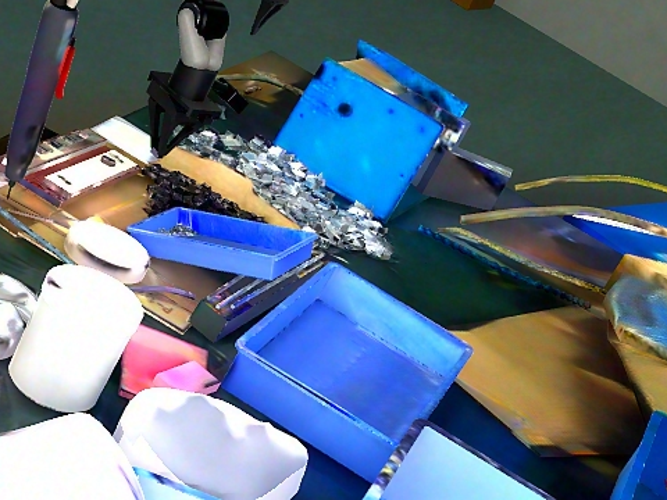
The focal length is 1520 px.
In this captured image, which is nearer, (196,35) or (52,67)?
(52,67)

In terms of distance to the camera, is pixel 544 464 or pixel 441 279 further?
pixel 441 279

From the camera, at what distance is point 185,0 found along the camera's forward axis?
207.5 cm

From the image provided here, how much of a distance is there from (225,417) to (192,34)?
2.317 ft

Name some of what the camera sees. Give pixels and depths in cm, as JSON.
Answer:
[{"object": "box", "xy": [410, 156], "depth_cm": 250.3}, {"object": "blue bin", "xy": [252, 249], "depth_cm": 205.6}, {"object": "large blue tray", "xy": [370, 364], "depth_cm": 203.1}]

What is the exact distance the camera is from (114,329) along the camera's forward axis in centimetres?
153.7

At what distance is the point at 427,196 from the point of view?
274.9cm

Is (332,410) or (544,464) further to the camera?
(544,464)

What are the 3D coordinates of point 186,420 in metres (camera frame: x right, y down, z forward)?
(-0.145, 0.168, 1.492)

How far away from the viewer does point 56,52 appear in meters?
1.77

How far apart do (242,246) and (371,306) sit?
20.1 cm

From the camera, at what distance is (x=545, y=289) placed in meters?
2.61

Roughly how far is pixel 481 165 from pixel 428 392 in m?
0.80

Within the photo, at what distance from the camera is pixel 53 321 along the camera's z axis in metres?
1.54

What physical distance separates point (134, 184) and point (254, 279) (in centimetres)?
29.4

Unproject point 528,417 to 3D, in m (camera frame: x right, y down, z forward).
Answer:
(0.272, 0.234, 2.123)

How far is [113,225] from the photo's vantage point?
2024 mm

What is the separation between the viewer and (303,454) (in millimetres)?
1596
